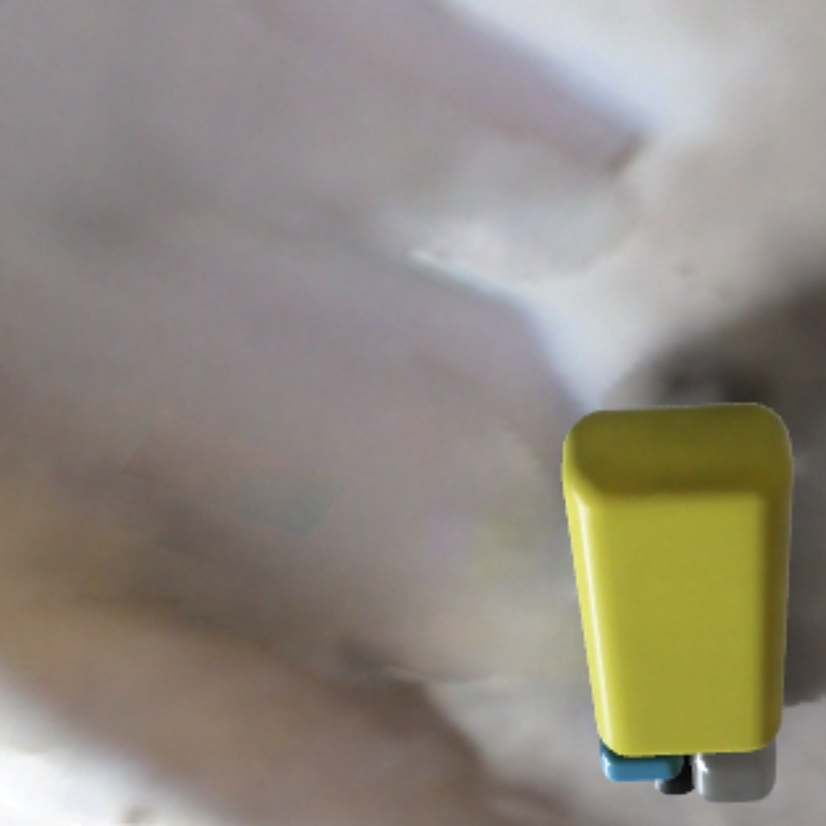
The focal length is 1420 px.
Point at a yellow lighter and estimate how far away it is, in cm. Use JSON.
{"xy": [716, 577], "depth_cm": 13.4}
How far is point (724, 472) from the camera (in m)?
0.125
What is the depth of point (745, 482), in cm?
12.5
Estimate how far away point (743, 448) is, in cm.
12.5
